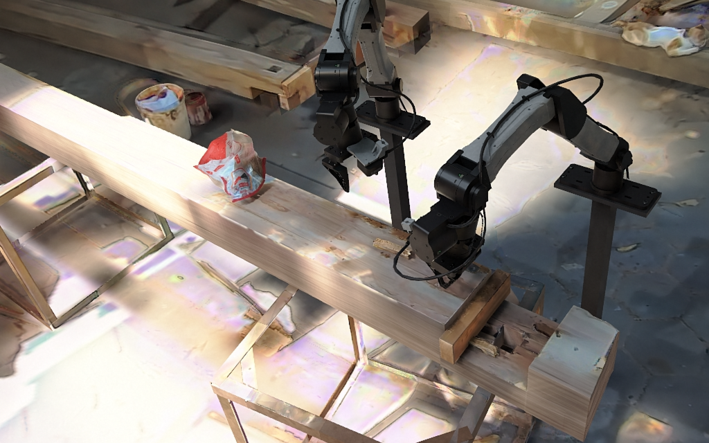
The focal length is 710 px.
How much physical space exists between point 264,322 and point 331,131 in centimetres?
47.8

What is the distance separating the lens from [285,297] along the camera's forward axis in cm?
164.0

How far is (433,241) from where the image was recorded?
115.8cm

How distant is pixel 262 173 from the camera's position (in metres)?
1.746

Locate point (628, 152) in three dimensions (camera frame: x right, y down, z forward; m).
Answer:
(0.556, -0.140, 1.449)

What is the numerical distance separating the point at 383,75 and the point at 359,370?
894 mm

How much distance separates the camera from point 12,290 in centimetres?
258.1

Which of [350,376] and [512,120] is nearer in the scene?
[512,120]

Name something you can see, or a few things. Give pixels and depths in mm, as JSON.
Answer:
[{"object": "wooden block", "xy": [488, 296], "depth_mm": 1403}, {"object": "brown trestle", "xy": [249, 391], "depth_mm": 1450}]

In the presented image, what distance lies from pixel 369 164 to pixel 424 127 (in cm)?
45.6

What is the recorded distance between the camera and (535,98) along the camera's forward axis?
1197 mm

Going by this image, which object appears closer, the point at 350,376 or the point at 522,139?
the point at 522,139

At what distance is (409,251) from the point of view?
1.486 meters

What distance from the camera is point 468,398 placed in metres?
1.999

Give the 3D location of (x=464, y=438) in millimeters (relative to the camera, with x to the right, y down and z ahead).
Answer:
(202, 399, 1310)

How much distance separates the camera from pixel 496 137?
117.3 cm

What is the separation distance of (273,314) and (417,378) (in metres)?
0.631

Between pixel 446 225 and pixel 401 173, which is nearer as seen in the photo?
pixel 446 225
